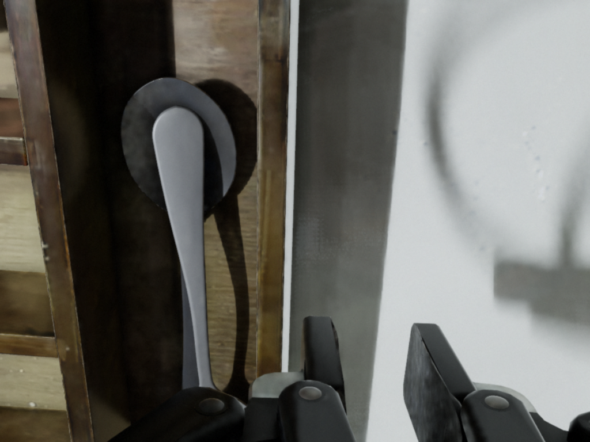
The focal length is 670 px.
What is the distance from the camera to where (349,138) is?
243 millimetres

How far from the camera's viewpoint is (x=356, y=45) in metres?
0.227

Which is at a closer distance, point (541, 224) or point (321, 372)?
point (321, 372)

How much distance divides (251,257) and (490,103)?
10.4 cm

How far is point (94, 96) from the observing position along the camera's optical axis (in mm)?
228

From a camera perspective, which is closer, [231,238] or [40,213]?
[40,213]

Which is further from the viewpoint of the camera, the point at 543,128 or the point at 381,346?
the point at 381,346

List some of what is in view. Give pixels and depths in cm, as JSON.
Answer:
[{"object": "long handled spoon", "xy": [180, 188], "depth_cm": 22.6}]

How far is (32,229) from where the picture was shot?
10.06 inches

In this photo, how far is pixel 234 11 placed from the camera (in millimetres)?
216

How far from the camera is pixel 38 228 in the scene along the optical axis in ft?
0.683

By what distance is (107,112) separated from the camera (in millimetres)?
233

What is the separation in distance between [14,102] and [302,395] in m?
0.161

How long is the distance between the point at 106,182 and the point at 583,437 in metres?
0.182

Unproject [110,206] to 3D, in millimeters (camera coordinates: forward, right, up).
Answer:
(249, -69, 5)

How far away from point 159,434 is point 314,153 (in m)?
0.153

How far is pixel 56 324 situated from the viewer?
0.224 metres

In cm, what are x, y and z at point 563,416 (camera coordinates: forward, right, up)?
(29.3, 11.8, -8.6)
